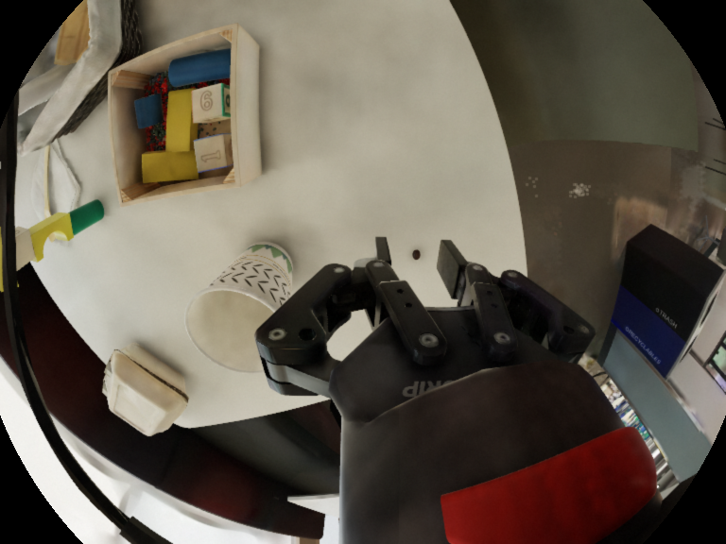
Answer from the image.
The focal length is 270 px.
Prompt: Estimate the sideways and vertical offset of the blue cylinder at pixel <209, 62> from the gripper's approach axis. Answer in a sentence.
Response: The in-plane displacement from the gripper axis to the blue cylinder at pixel <209, 62> amounts to 15.7 cm to the left and 15.1 cm up.

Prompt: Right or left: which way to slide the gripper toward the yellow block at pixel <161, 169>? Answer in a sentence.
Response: That's left.

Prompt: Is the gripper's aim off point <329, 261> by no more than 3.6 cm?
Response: nope

